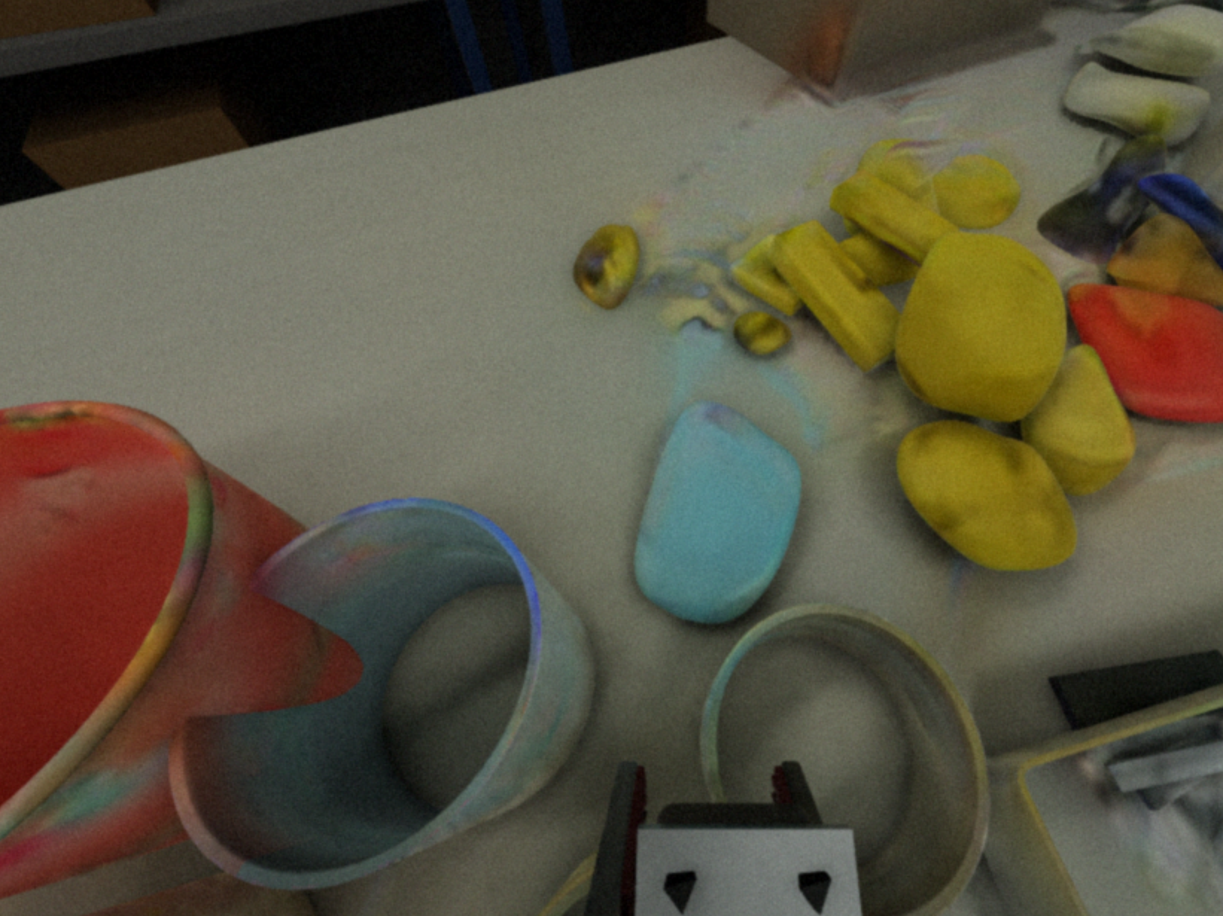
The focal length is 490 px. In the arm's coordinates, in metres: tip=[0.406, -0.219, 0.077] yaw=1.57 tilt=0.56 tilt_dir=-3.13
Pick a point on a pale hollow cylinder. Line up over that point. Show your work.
Pale hollow cylinder: pixel (309, 763)
Going straight down, the gripper lands at: (701, 775)
Error right in the picture ≈ -0.130 m
Error up in the picture ≈ 0.006 m
Picture right, in the arm's axes = (cos(yaw), sin(yaw)) = (cos(1.57), sin(1.57)) = (0.001, 1.000)
Picture up, in the arm's axes = (-sin(yaw), cos(yaw)) = (-1.000, 0.001)
Move = error right × picture right + error up × picture up = -0.130 × (0.001, 1.000) + 0.006 × (-1.000, 0.001) = (-0.006, -0.130) m
New position = tip + move = (0.406, -0.219) + (-0.006, -0.130) = (0.400, -0.349) m
Distance to move = √((-0.006)² + (-0.130)²) = 0.130 m
Lined up before the move (within 0.02 m)? 0.130 ≥ 0.02, so no
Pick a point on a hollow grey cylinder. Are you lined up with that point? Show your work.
Hollow grey cylinder: pixel (939, 833)
Going straight down, the gripper lands at: (701, 775)
Error right in the picture ≈ 0.078 m
Error up in the picture ≈ -0.014 m
Picture right, in the arm's axes = (cos(yaw), sin(yaw)) = (cos(1.57), sin(1.57)) = (0.001, 1.000)
Picture up, in the arm's axes = (-sin(yaw), cos(yaw)) = (-1.000, 0.001)
Move = error right × picture right + error up × picture up = 0.078 × (0.001, 1.000) + (-0.014) × (-1.000, 0.001) = (0.014, 0.078) m
New position = tip + move = (0.406, -0.219) + (0.014, 0.078) = (0.420, -0.141) m
Distance to move = √(0.014² + 0.078²) = 0.079 m
Lined up (within 0.02 m)? 0.079 ≥ 0.02, so no
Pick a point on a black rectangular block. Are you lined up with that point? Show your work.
Black rectangular block: pixel (1128, 687)
Going straight down, the gripper lands at: (701, 775)
Error right in the picture ≈ 0.183 m
Error up in the picture ≈ 0.032 m
Picture right, in the arm's axes = (cos(yaw), sin(yaw)) = (cos(1.57), sin(1.57)) = (0.001, 1.000)
Picture up, in the arm's axes = (-sin(yaw), cos(yaw)) = (-1.000, 0.001)
Move = error right × picture right + error up × picture up = 0.183 × (0.001, 1.000) + 0.032 × (-1.000, 0.001) = (-0.032, 0.183) m
New position = tip + move = (0.406, -0.219) + (-0.032, 0.183) = (0.374, -0.036) m
Distance to move = √((-0.032)² + 0.183²) = 0.186 m
Lined up (within 0.02 m)? 0.186 ≥ 0.02, so no
